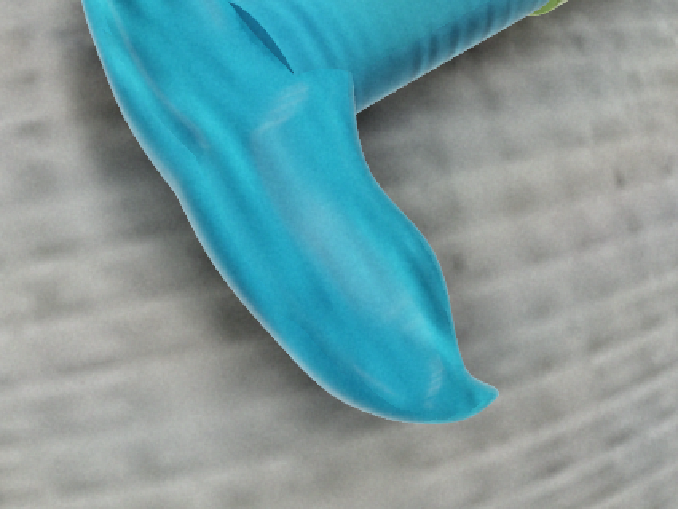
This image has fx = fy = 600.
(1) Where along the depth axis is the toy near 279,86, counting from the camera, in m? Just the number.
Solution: 0.057
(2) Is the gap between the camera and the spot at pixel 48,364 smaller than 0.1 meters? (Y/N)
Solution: Y.
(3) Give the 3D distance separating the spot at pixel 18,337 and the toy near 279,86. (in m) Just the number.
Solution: 0.047
